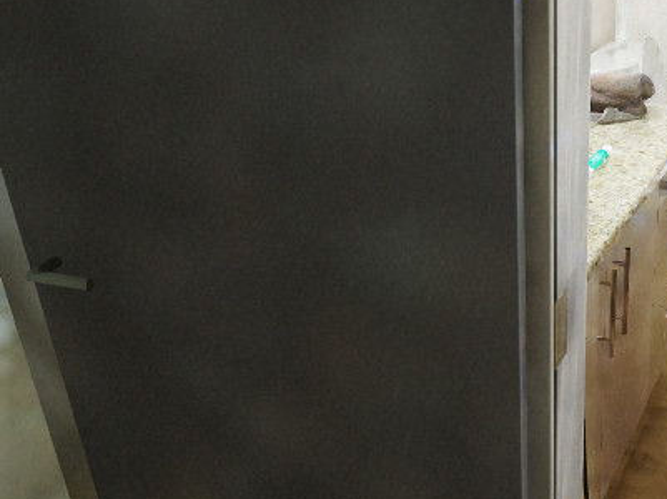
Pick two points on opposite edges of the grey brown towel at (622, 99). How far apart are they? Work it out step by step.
Real size ~ 12.5 cm
Edges: (622, 73), (622, 122)
Apparent size = 122 - 73 = 49 px
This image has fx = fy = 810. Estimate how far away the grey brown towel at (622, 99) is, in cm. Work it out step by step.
Depth = focal length * real size / apparent size = 810 * 12.5 / 49 = 206.6 cm
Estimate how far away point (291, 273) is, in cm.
110.7
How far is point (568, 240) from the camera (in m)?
1.025
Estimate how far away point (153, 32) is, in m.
1.026
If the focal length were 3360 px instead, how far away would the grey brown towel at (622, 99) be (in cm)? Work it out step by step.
Depth = focal length * real size / apparent size = 3360 * 12.5 / 49 = 857.1 cm
